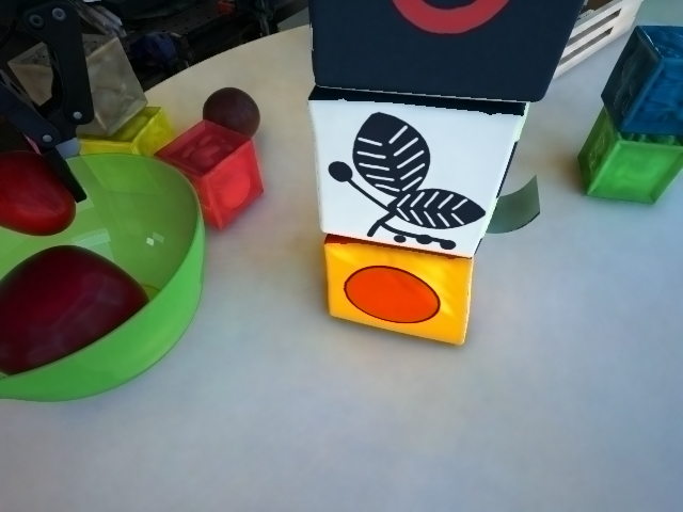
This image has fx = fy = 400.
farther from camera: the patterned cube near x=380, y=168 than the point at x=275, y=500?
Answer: No.
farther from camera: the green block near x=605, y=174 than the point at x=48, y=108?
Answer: Yes.
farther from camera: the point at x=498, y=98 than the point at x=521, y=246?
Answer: No.
